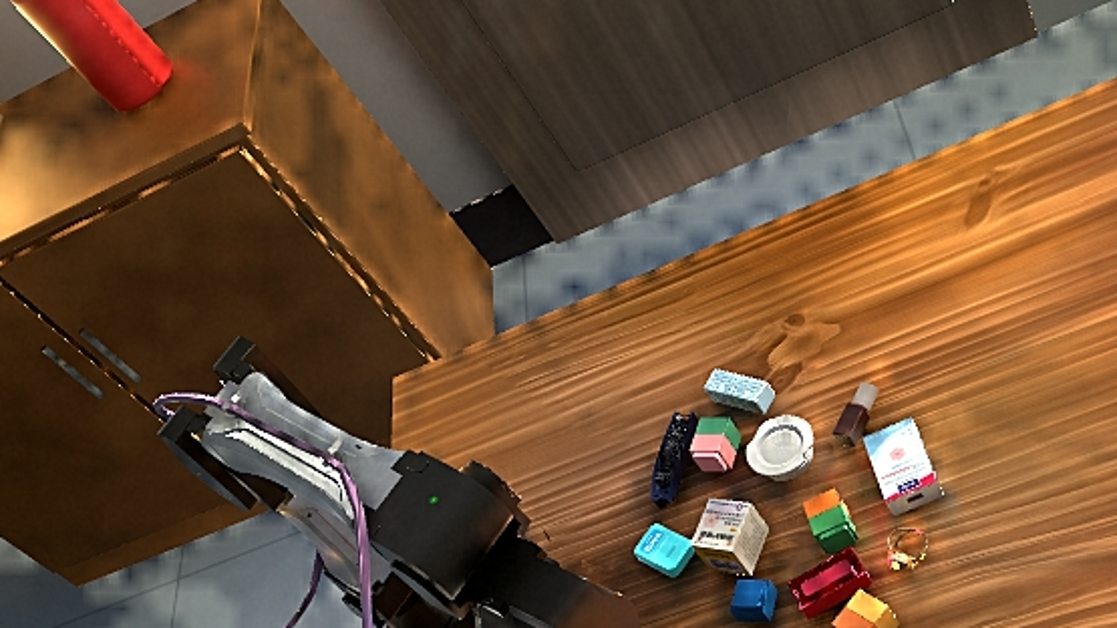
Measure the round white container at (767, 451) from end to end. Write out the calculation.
Real span ≈ 6.5 cm
Edge pixels: (746, 448), (813, 448)
Apparent span = 813 - 746 = 67 px
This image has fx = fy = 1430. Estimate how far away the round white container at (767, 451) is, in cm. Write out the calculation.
Depth = focal length × real span / apparent span = 1430 × 6.5 / 67 = 138.7 cm
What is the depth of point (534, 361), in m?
1.587
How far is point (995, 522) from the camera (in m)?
1.208
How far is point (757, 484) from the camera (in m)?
1.346
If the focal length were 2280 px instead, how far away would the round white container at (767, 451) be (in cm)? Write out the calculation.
Depth = focal length × real span / apparent span = 2280 × 6.5 / 67 = 221.2 cm
